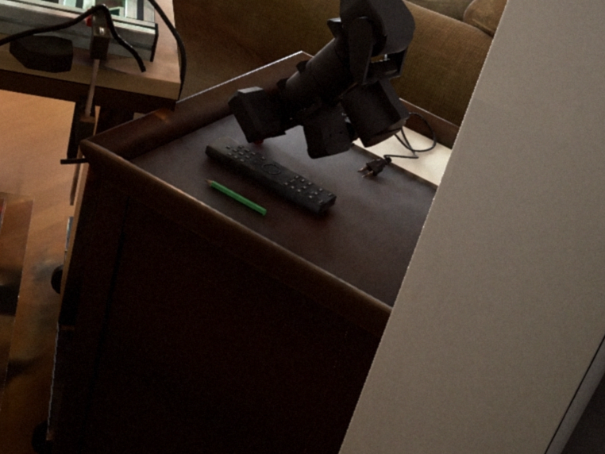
> What's the depth of the black remote control at column 245, row 160 in this frame?
1.23 m.
> What's the depth to the black cable at column 375, row 167?
1.32 m.
> What's the z-distance of the spot at column 215, row 137 from the camera?
1.30 m.
